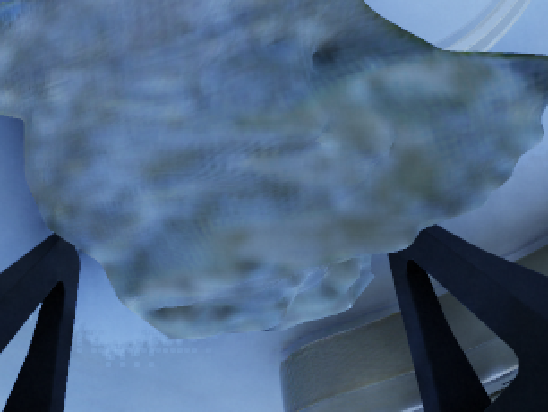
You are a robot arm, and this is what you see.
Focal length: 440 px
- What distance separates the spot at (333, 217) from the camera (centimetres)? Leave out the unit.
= 6.4
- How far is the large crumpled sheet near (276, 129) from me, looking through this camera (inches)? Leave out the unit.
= 2.1
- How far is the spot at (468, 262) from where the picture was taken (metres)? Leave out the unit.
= 0.082
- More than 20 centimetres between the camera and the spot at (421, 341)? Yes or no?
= no
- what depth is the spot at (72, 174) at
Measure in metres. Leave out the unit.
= 0.084
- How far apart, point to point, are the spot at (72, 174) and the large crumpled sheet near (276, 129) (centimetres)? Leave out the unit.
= 5.1
